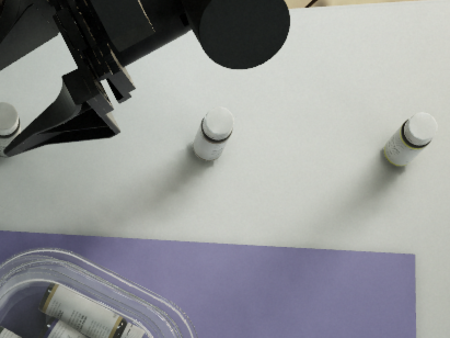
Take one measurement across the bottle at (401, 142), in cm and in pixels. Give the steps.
True span ≈ 2.3 cm
Edge pixels: (393, 134), (415, 156)
Span in the image = √((415 − 393)² + (156 − 134)²) = 31 px
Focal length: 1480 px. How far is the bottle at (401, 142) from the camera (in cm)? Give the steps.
Depth = focal length × true span ÷ span in the image = 1480 × 2.3 ÷ 31 = 109.8 cm
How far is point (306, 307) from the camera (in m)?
1.110
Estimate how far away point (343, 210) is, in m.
1.132
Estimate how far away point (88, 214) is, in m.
1.125
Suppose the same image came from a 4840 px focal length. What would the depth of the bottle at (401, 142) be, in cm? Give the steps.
Depth = focal length × true span ÷ span in the image = 4840 × 2.3 ÷ 31 = 359.1 cm
